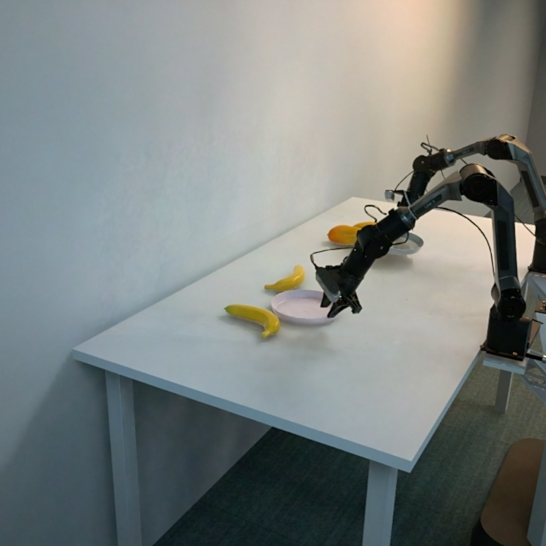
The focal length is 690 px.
* **camera-to-yellow banana seen at <249, 311> distance:** 1.7 m.
* **foreground pick, the spot at pixel <508, 306> vs the spot at pixel <200, 62>:** The spot at pixel <508, 306>.
* **depth of the spot at pixel <120, 342>:** 1.6 m.
* **distance camera to the spot at pixel <354, 215>:** 2.6 m.
* **the yellow banana seen at <249, 311> ↔ the spot at pixel <509, 146> distance:** 0.9 m.
